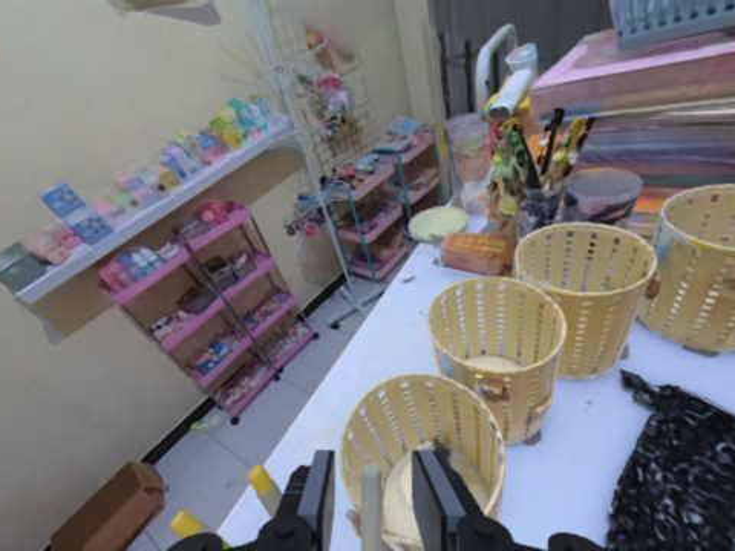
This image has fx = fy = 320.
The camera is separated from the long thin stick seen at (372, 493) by 11.6 cm.
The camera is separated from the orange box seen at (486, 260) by 37.4 cm.
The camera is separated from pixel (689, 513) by 19.5 cm.
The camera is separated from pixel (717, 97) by 25.7 cm.
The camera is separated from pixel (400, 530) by 22.1 cm.
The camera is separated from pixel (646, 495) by 20.5 cm.
